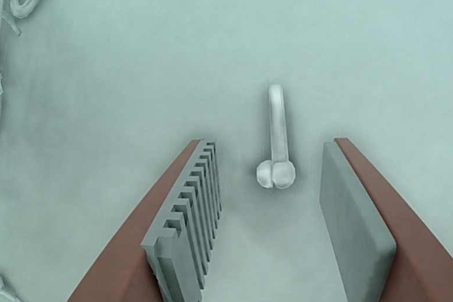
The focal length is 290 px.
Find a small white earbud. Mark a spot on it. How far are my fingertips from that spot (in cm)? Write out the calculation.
Where the fingertips would meet: at (270, 173), depth ≈ 7.5 cm
Small white earbud: at (278, 170), depth ≈ 7.7 cm
Forward = object depth − fingertip depth = 7.7 − 7.5 = 0.2 cm
Right of the fingertips ≈ 0.2 cm
Down from the fingertips ≈ -0.1 cm
Straight-line distance = √(forward² + right² + down²) = √(0.2² + 0.2² + (-0.1)²) = 0.3 cm
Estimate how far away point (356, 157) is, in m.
0.060
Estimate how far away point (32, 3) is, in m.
0.068
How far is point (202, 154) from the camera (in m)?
0.061
